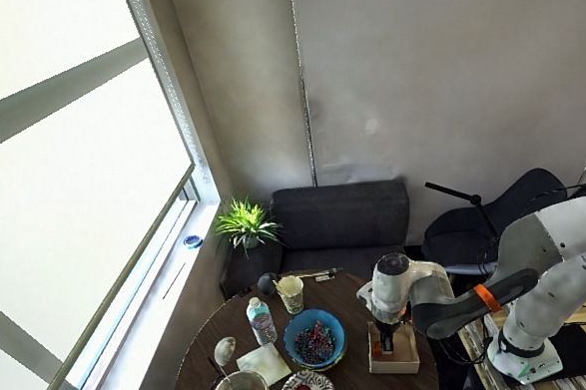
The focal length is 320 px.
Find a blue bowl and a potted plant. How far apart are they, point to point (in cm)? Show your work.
Blue bowl: at (332, 324), depth ≈ 98.0 cm
Potted plant: at (254, 226), depth ≈ 188.7 cm
Gap across the image ≈ 51.9 cm
Depth gap = 188.7 − 98.0 = 90.7 cm
Straight-line distance = √(gap across the image² + depth gap²) = √(51.9² + 90.7²) = 104.5 cm
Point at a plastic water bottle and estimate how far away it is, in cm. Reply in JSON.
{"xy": [264, 338], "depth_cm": 98.7}
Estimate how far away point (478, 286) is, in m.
0.64
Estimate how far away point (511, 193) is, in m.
2.14
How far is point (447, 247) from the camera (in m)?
2.23
